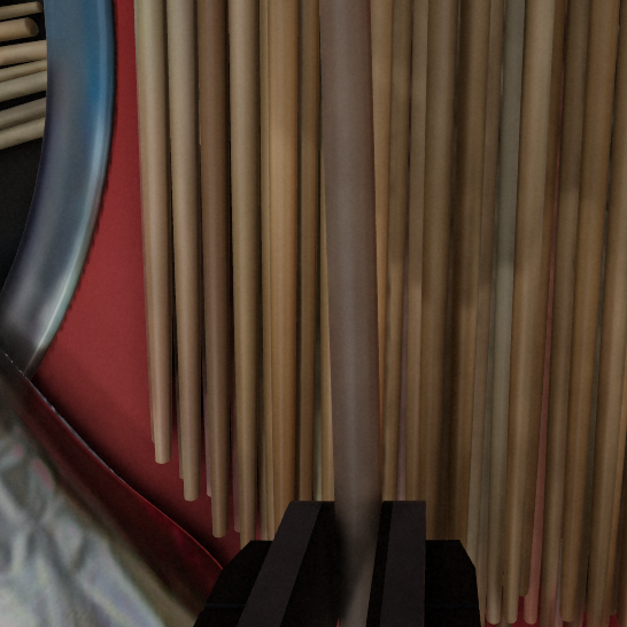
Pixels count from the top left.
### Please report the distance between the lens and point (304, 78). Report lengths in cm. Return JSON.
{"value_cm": 12.8}

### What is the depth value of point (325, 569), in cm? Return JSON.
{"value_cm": 8.7}

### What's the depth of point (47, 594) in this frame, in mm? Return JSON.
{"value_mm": 173}

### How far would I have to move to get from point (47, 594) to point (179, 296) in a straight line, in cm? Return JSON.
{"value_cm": 8.0}

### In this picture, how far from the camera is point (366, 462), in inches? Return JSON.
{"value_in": 3.3}

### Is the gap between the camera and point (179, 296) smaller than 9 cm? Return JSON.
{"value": false}

